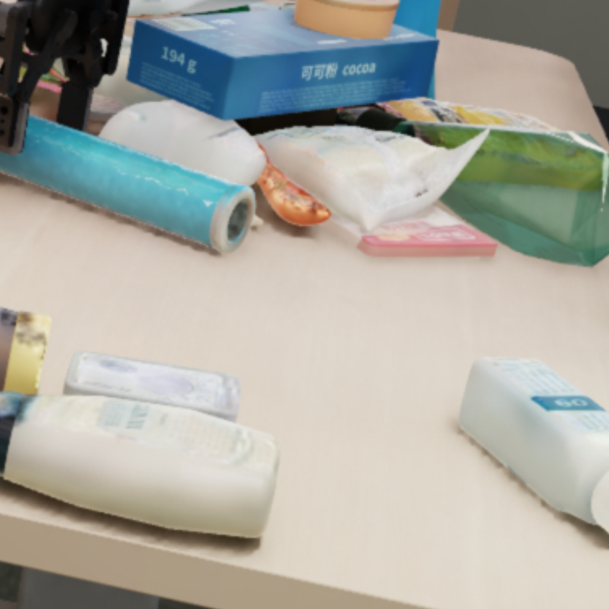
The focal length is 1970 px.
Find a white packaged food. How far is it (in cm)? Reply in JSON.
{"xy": [377, 165], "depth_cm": 140.0}
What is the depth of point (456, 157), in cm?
143.2
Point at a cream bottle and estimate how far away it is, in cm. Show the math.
Pixel: (149, 485)
Edge pixels: (10, 440), (276, 484)
Apparent size = sqrt((276 - 10)^2 + (484 - 440)^2) = 270 px
Real size ≈ 12.1 cm
Distance = focal length * real size / apparent size = 1970 * 12.1 / 270 = 88.3 cm
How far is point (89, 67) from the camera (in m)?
1.368
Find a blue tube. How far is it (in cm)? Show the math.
Pixel: (96, 178)
Edge pixels: (53, 191), (74, 129)
Apparent size = sqrt((74 - 53)^2 + (191 - 129)^2) = 65 px
Real size ≈ 4.5 cm
Distance = focal length * real size / apparent size = 1970 * 4.5 / 65 = 136.4 cm
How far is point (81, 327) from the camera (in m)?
1.124
